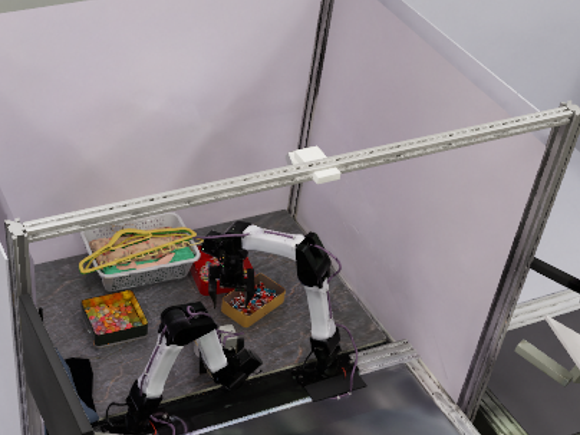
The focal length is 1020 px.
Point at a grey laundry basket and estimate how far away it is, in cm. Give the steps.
Location: (105, 279)
Endpoints: (103, 284), (200, 256)
Size in the image = √((200 - 103)² + (284 - 256)²) = 101 px
True size ≈ 32.5 cm
Depth = focal length × true size / size in the image = 1020 × 32.5 / 101 = 328.2 cm
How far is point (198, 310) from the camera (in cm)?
271.0
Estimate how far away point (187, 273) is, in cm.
334.0
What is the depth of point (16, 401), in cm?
227.9
